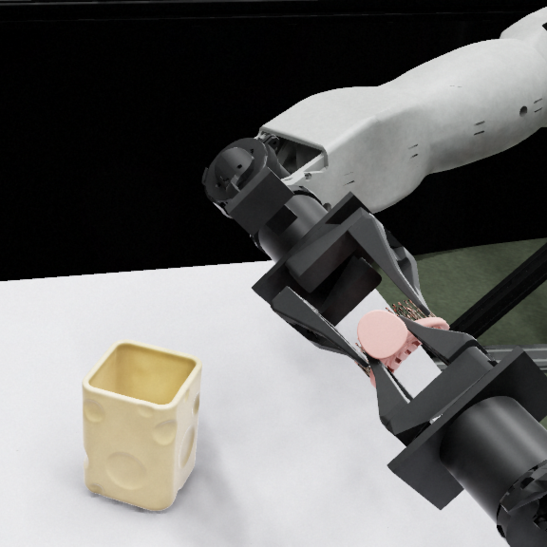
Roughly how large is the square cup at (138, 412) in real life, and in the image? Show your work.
Physical size ≈ 13.3 cm
Endpoints: (132, 504), (144, 342)
Apparent size = sqrt((144 - 132)^2 + (504 - 342)^2) = 162 px
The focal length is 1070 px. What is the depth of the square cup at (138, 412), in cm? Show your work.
Distance = focal length * physical size / apparent size = 1070 * 13.3 / 162 = 87.8 cm
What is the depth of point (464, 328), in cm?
214.2
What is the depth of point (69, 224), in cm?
217.5
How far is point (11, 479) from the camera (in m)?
0.909
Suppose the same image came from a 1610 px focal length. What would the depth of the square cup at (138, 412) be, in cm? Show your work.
Distance = focal length * physical size / apparent size = 1610 * 13.3 / 162 = 132.2 cm
